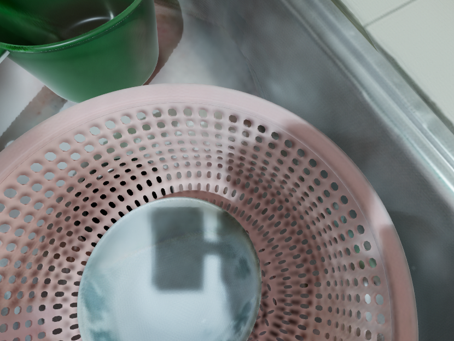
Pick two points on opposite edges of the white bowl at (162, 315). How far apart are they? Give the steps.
Actual size ≈ 13.1 cm
Edges: (78, 294), (261, 294)
Size in the image = 261 - 78 = 183 px
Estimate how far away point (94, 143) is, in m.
0.226
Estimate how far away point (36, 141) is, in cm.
20.1
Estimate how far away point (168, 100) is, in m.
0.216
